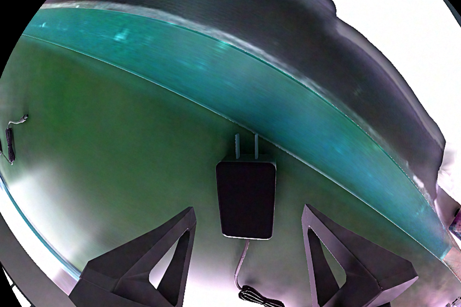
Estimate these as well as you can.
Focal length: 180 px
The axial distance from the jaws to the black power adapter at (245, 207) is 0.6 cm.
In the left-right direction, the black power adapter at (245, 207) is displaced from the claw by 0.2 cm to the left.
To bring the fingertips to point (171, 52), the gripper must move 5.5 cm to the left, 10.2 cm up and 4.2 cm forward.
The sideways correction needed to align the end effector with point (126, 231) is 14.0 cm to the left.
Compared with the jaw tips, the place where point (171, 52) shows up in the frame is higher.
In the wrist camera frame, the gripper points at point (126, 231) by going down.
